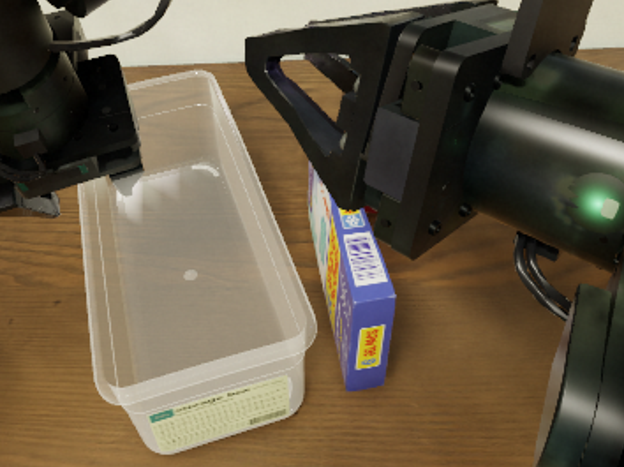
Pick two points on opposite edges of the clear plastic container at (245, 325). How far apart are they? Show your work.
Real span: about 13.1 cm
Opposite edges: (86, 291), (278, 227)
Span in the image = sqrt((278 - 86)^2 + (291 - 227)^2) = 202 px
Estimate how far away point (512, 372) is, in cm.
43.9
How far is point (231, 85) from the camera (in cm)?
74.9
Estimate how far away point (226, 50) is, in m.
0.779
